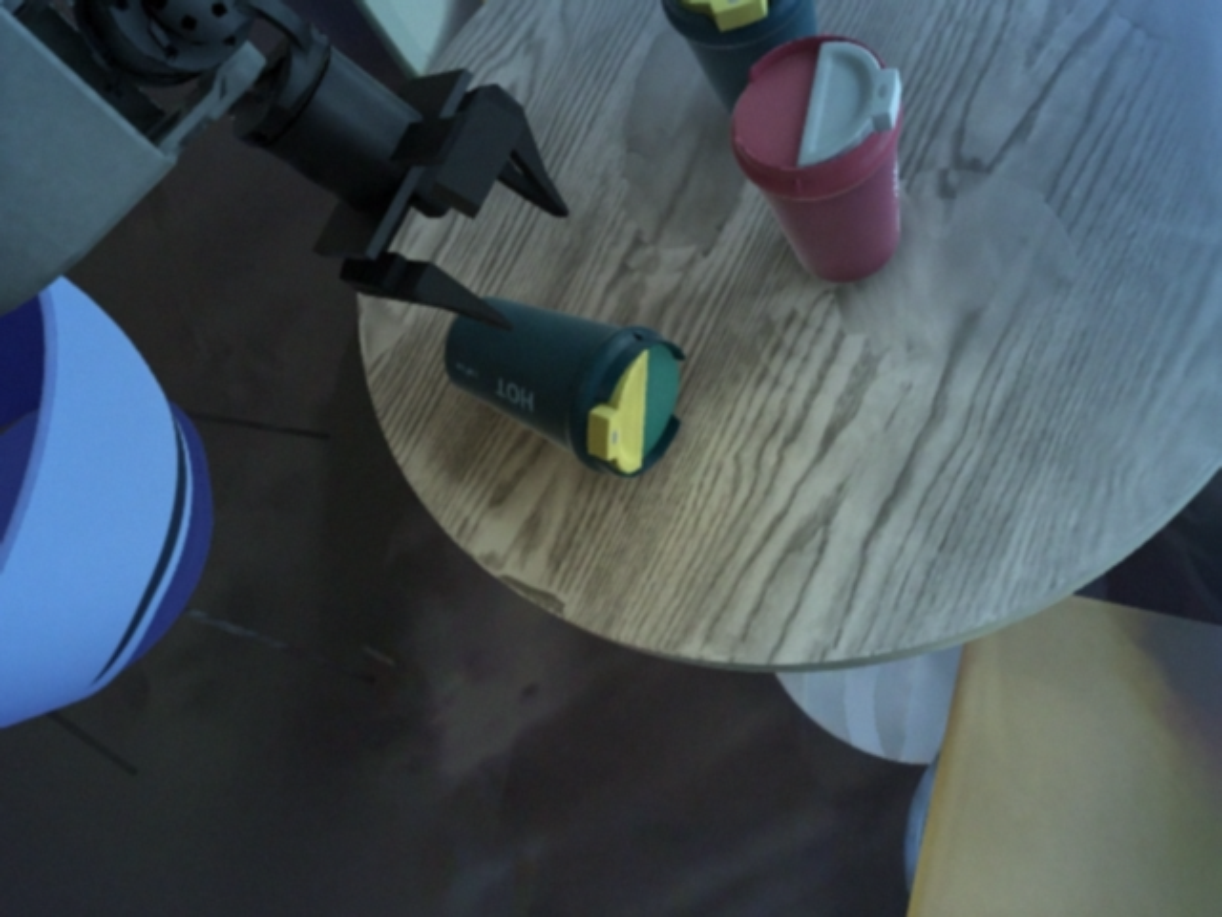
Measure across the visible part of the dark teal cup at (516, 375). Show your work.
Real span ≈ 6.8 cm
Edges: (502, 414), (544, 307)
Span in the image = √((544 − 502)² + (414 − 307)²) = 115 px
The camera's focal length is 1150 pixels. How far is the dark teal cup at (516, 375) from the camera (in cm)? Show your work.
Depth = focal length × real span ÷ span in the image = 1150 × 6.8 ÷ 115 = 68.0 cm
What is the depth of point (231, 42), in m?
0.488
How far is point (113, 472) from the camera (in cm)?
133.6
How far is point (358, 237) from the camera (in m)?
0.547
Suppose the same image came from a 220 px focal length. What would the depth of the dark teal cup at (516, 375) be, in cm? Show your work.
Depth = focal length × real span ÷ span in the image = 220 × 6.8 ÷ 115 = 13.0 cm
